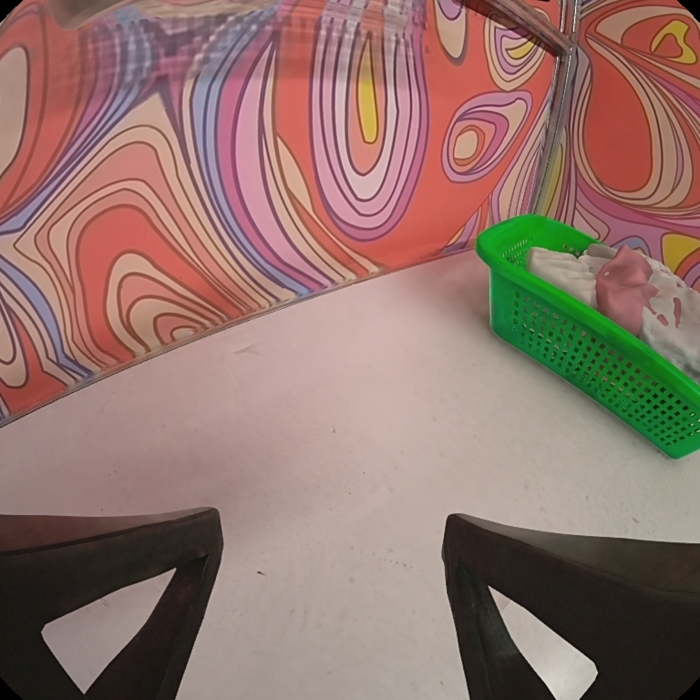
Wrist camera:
From the end effector fingertips to the green plastic basket seen at column 588, row 320 it is 25.9 cm.
The vertical component of point column 345, row 365's offset from the gripper axis, in the wrist image, is 2.4 cm up.
The horizontal offset in the image from the tool tip to point column 22, row 485 is 28.9 cm to the left.
Pointing the TCP at point column 22, row 485 means moving it in the image down.
